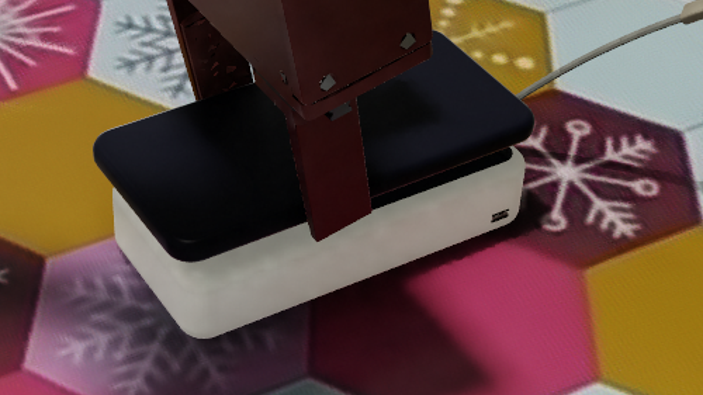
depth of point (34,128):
25.6 inches
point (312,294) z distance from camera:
22.6 inches
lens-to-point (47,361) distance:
21.6 inches
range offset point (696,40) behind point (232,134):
6.0 inches
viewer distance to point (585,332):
22.6 inches
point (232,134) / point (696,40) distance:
9.8 inches
